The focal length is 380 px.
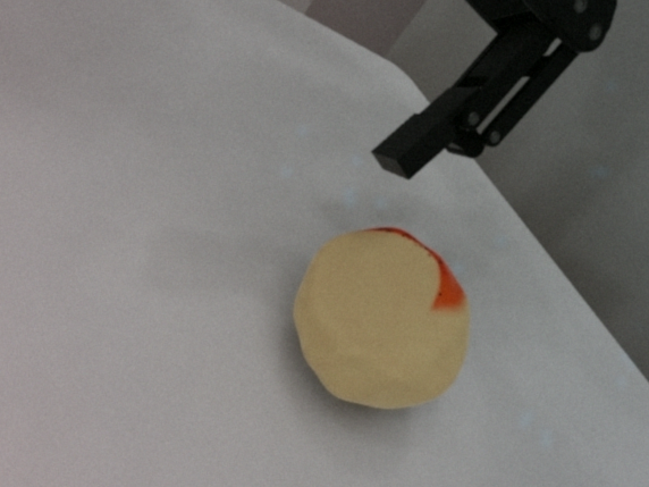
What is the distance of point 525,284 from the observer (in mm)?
302

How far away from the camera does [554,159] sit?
0.466 m

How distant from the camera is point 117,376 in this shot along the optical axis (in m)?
0.097

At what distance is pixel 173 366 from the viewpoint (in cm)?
10.6

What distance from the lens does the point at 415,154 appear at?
0.357ft

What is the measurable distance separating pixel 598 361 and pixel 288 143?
290mm

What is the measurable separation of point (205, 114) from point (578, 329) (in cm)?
32.5

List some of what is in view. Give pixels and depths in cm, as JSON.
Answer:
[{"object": "round pastry", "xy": [351, 297], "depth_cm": 11.1}]

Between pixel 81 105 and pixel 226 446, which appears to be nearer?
pixel 226 446

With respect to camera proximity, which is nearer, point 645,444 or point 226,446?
point 226,446

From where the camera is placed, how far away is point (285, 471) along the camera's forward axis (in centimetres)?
10.7

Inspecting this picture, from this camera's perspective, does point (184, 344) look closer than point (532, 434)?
Yes

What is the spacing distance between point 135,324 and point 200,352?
20 millimetres

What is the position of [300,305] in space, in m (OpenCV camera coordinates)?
(-0.008, 0.019, 0.117)

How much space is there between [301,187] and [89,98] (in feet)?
0.322

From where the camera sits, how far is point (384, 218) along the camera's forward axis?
0.229 m

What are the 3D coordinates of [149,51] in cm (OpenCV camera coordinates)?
(-8.9, -9.7, 18.8)

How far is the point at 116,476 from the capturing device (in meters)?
0.085
